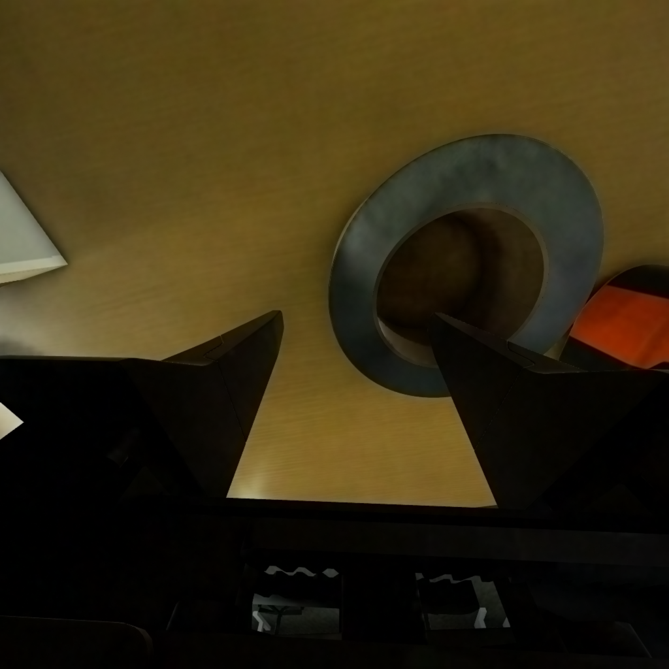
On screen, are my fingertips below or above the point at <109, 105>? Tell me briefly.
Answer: In the shot, the fingertips are below the point at <109, 105>.
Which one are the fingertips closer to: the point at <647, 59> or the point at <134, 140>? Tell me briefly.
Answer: the point at <134, 140>
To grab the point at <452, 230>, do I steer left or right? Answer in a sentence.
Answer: I'm going with right.
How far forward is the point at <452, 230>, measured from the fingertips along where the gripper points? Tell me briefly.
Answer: About 5.9 cm along the axis.
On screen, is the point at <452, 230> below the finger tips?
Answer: No.
